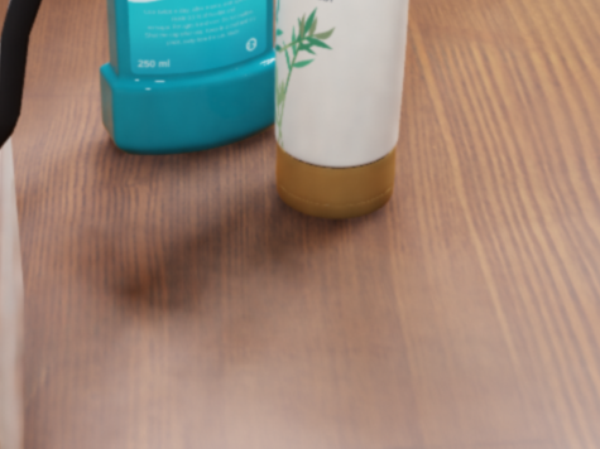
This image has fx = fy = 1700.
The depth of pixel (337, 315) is 60.8 cm.
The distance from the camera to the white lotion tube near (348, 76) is 62.4 cm.
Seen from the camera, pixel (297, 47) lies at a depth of 62.7 cm.
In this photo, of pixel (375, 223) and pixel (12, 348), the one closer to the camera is pixel (12, 348).
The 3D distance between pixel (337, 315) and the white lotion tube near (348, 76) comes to 8.9 cm.
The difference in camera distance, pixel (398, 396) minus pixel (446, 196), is -10.7 cm.
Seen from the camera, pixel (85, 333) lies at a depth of 59.6 cm.
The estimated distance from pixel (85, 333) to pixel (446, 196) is 16.4 cm.
